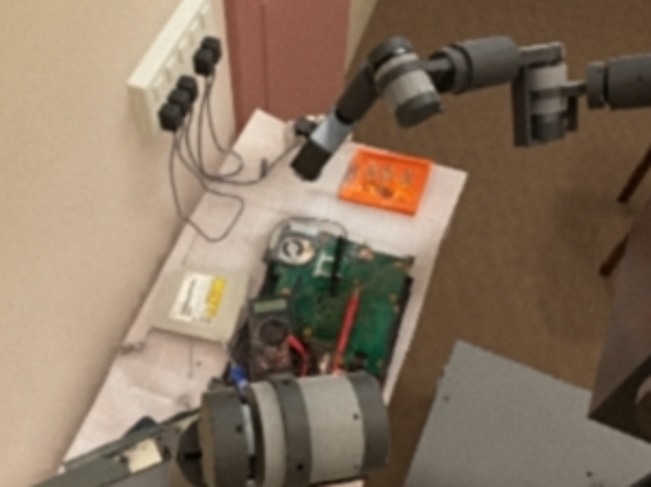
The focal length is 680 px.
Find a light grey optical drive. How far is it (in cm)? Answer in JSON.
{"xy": [220, 307], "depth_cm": 106.7}
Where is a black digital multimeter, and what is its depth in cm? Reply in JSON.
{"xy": [266, 311], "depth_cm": 103.4}
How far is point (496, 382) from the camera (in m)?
1.465
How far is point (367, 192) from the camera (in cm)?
120.6
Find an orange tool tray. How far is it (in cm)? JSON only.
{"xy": [391, 190], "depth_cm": 120.9}
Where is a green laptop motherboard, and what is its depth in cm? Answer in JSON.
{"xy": [309, 307], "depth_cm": 106.2}
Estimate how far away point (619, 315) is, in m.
0.750
